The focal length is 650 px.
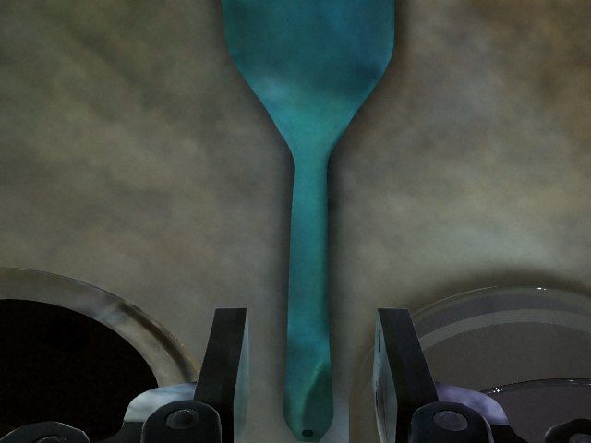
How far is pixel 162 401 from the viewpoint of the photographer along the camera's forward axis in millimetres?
115

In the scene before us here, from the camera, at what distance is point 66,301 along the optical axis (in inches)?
8.15

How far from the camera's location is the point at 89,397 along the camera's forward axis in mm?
267

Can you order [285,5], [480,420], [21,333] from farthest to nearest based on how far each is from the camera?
1. [21,333]
2. [285,5]
3. [480,420]

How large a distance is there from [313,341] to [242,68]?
0.084 metres

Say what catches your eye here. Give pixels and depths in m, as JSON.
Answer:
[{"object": "teal utensil", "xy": [331, 39], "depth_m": 0.153}]

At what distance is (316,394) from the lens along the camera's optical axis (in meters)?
0.209

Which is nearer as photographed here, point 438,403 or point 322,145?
point 438,403

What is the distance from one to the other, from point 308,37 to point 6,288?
0.123 metres

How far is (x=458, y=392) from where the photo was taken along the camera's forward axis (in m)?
0.118

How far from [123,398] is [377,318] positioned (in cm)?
15.9

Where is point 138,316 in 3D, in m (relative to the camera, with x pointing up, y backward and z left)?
(-0.030, -0.210, 0.050)

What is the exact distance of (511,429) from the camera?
0.108 m

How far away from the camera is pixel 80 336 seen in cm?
27.1

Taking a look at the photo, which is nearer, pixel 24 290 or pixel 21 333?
pixel 24 290

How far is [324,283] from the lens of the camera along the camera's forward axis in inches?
7.21

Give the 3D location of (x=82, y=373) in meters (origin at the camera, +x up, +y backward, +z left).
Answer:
(-0.061, -0.265, 0.086)

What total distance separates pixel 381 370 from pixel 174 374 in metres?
0.114
